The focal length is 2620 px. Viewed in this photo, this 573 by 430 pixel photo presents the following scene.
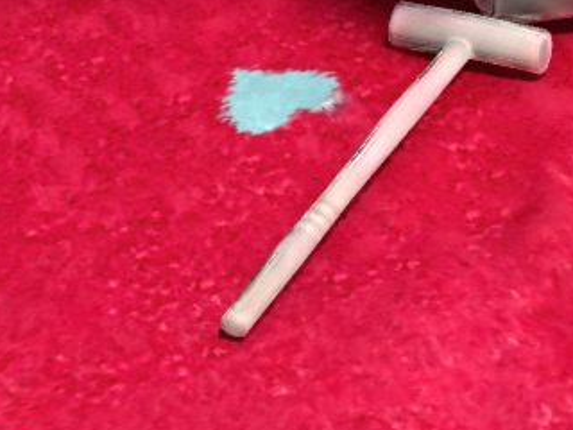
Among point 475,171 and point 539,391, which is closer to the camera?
point 539,391

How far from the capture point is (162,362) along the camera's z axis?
567 mm

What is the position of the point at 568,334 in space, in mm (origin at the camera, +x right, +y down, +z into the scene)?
(61, 26, 571)

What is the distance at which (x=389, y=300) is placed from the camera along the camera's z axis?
0.579 meters

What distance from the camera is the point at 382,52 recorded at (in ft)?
2.173

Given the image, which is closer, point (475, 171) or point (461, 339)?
point (461, 339)

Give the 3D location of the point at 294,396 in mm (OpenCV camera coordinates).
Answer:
(2, 38, 555)

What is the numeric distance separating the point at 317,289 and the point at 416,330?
0.028 m

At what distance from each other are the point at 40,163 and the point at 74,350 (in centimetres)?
7.4

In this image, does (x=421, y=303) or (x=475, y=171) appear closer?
(x=421, y=303)

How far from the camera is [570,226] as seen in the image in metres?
0.601

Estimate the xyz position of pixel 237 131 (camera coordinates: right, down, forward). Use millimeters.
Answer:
(-12, -20, 638)

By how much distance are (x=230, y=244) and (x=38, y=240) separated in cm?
4.5

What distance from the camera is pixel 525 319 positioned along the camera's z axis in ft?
1.891

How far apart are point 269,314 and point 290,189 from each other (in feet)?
0.160

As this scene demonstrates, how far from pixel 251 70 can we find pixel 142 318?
0.101 metres

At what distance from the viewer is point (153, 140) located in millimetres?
637

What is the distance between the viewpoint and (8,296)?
58.9 centimetres

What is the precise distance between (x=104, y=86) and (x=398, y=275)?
0.360ft

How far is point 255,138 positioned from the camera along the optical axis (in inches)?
24.99

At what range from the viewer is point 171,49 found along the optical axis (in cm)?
67.1
